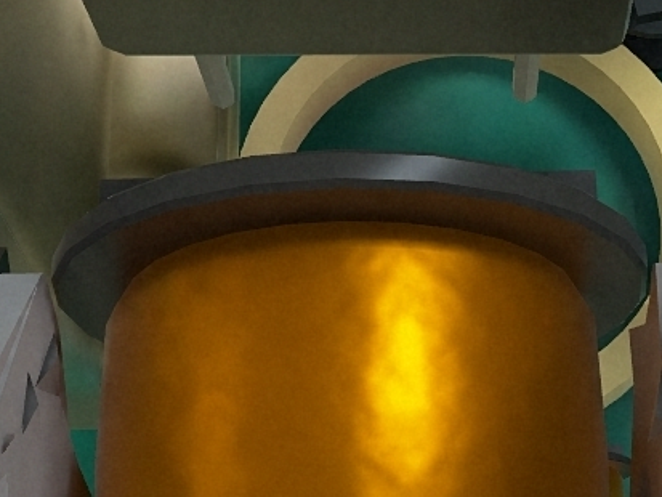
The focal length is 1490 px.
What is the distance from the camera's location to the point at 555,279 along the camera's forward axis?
64 mm

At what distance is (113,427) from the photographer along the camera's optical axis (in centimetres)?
6.4

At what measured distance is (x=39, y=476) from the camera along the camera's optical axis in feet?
0.211

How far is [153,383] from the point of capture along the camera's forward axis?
62 mm

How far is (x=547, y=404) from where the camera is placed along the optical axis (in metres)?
0.061

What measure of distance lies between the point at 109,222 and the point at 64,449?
0.041ft

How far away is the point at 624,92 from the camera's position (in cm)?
32.9

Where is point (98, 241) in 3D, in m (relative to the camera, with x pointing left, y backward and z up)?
(0.010, -0.064, 0.000)

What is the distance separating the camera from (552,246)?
6.5 centimetres

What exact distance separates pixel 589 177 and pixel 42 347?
26 millimetres

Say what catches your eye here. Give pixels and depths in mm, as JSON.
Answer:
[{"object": "orange copper coil", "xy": [287, 449], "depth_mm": 58}]

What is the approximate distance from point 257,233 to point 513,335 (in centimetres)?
1.1

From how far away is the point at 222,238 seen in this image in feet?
0.208

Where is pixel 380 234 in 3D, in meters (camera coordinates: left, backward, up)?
(-0.002, -0.061, 0.001)

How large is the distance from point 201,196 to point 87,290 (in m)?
0.012
